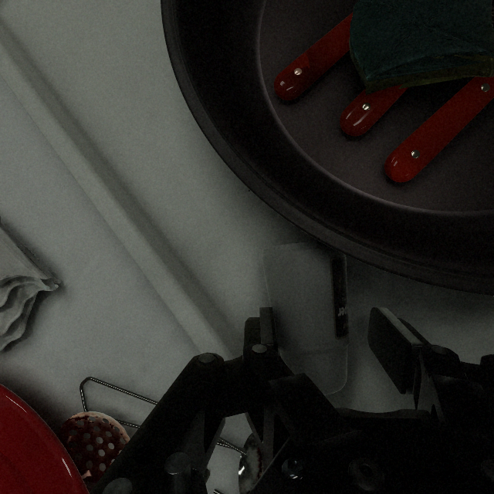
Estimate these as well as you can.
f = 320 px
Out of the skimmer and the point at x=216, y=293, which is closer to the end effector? point at x=216, y=293
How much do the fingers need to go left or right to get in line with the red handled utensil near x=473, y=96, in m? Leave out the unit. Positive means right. +0.083
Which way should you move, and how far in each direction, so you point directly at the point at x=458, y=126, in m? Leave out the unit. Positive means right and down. +0.075, -0.098
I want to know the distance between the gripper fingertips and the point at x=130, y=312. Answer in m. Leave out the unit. 0.117
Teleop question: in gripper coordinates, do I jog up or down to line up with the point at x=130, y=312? down
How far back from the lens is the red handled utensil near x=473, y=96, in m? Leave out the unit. 0.170
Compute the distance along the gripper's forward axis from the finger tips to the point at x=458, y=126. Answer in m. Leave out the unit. 0.033
